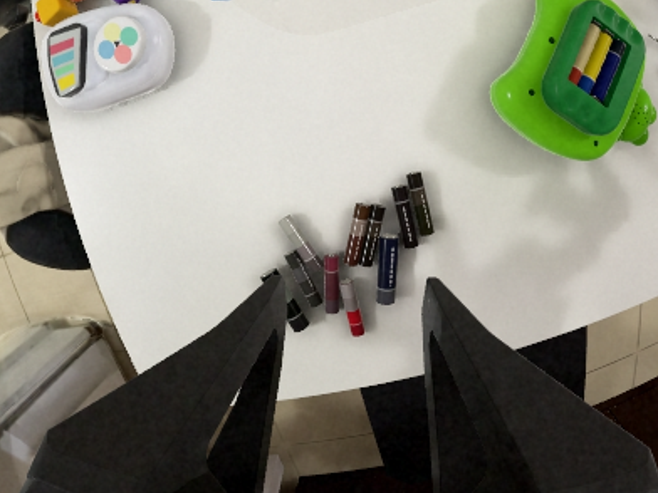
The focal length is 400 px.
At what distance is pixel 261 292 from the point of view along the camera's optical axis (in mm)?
97

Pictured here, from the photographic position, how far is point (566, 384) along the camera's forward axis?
0.932 m

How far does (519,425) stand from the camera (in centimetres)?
4.8

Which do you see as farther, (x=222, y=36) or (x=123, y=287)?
(x=123, y=287)

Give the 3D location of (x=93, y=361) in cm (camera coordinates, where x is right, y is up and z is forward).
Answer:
(-76.1, -38.7, 112.5)

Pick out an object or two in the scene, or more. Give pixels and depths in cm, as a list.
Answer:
- green frog toy (551,39): 19.6 cm
- white music toy (101,56): 22.3 cm

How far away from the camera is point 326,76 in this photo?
0.251 meters

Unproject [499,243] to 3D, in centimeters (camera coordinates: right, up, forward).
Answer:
(12.4, 0.0, 27.6)

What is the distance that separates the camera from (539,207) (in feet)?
0.874

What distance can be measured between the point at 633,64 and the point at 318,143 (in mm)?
216

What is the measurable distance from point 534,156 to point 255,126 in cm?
19.8

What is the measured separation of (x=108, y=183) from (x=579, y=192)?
14.34 inches

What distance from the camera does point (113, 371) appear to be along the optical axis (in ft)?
3.957

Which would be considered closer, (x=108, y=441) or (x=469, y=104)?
(x=108, y=441)

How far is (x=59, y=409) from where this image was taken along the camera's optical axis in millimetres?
920

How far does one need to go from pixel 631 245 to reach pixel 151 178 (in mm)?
387

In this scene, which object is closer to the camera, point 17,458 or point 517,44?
point 517,44

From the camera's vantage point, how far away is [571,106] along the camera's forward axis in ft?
0.633
